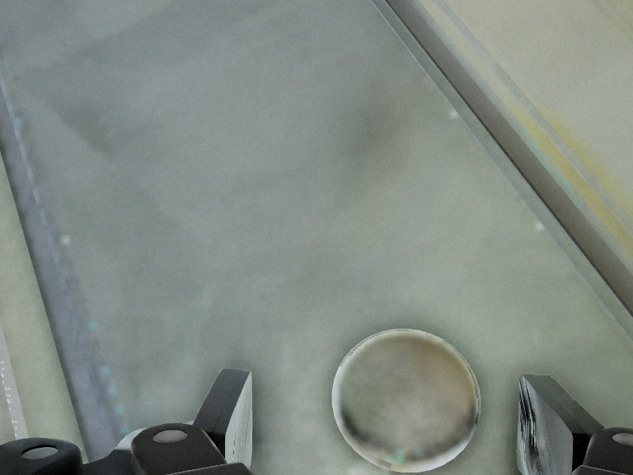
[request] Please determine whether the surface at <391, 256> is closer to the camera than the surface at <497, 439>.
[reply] No.
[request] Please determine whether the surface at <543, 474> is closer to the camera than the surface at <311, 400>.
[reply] Yes.
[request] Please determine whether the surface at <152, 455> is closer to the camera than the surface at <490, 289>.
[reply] Yes.
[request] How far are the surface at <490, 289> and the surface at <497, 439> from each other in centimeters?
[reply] 4.0
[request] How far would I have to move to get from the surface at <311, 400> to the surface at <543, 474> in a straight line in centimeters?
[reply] 5.7
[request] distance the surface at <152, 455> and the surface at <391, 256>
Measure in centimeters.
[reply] 10.1
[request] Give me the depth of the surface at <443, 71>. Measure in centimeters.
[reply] 25.6
